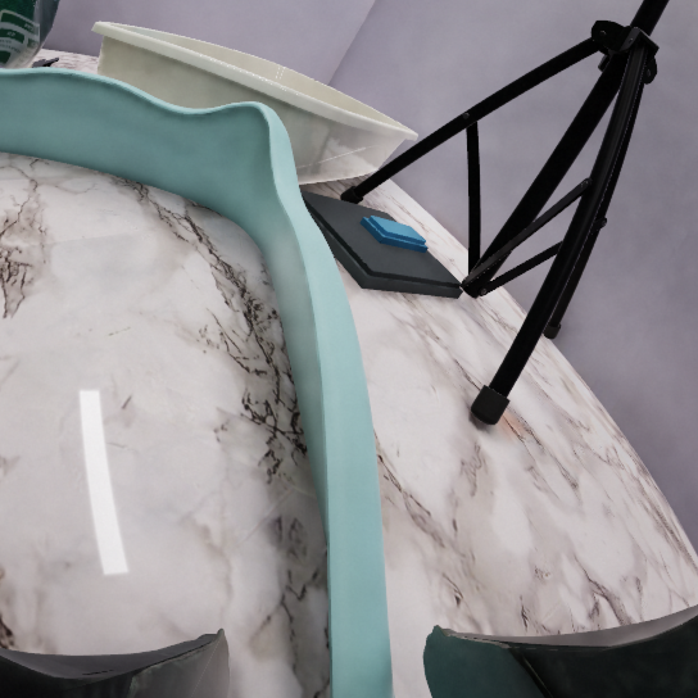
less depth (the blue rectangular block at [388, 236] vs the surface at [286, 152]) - The surface at [286, 152].
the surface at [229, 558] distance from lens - 4.4 inches.
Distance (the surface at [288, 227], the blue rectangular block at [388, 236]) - 5.9 inches.
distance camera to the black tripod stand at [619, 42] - 8.7 inches.
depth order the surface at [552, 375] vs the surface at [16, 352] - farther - The surface at [552, 375].
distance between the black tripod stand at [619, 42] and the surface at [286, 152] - 11.3 inches.
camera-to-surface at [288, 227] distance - 8.3 inches.
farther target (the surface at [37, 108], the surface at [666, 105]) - The surface at [666, 105].
